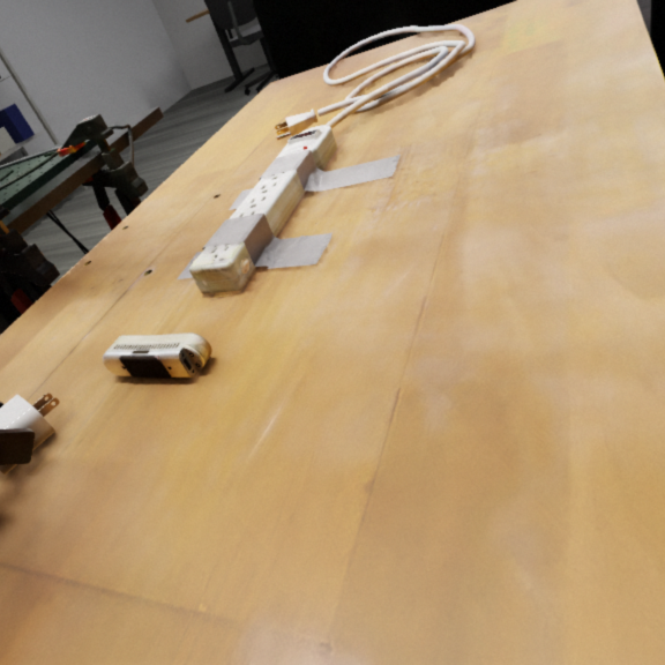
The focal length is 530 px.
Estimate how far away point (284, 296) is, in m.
0.404
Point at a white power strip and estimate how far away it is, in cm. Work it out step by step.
Location: (238, 266)
Edges: (190, 274), (252, 263)
Span in pixels = √((252 - 190)² + (274 - 263)²) = 63 px
Actual span ≈ 5.2 cm
Depth = focal length · actual span / span in pixels = 530 · 5.2 / 63 = 43.7 cm
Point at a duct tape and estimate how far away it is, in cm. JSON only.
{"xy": [315, 178], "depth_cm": 55.0}
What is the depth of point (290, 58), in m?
1.044
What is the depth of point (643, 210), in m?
0.323
